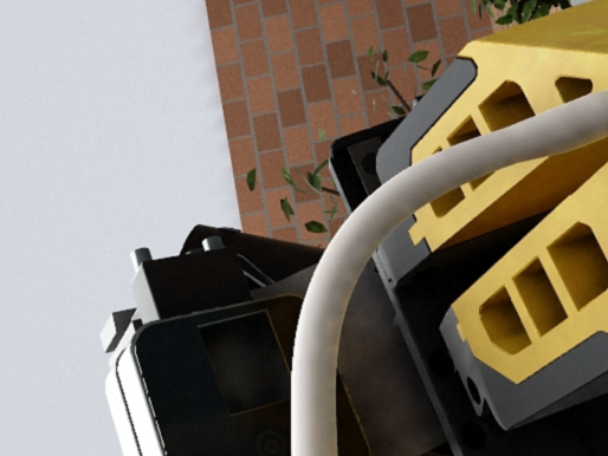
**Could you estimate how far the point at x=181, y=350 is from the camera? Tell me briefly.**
The point at x=181, y=350 appears at a camera distance of 15.7 cm.

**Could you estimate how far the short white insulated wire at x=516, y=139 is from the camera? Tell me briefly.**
The short white insulated wire at x=516, y=139 appears at a camera distance of 10.9 cm.

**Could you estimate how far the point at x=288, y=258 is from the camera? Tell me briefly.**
The point at x=288, y=258 appears at a camera distance of 26.8 cm.

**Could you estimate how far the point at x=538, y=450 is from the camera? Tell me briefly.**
The point at x=538, y=450 appears at a camera distance of 16.8 cm.

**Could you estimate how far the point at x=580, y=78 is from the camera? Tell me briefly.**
The point at x=580, y=78 appears at a camera distance of 12.7 cm.

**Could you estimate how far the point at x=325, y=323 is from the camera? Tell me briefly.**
The point at x=325, y=323 appears at a camera distance of 10.1 cm.

